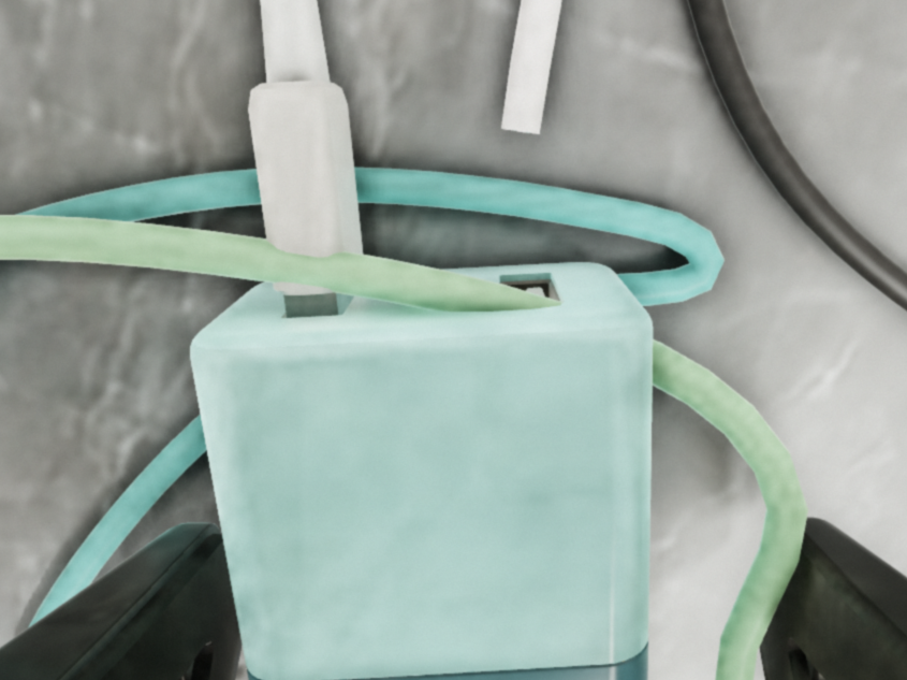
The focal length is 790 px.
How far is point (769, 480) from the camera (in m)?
0.07
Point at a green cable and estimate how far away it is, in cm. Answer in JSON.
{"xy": [349, 265], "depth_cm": 6.7}
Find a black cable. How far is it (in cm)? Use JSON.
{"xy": [809, 207], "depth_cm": 8.5}
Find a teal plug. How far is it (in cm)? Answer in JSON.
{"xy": [434, 563], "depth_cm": 7.0}
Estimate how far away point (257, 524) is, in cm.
6.8
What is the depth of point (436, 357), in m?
0.06
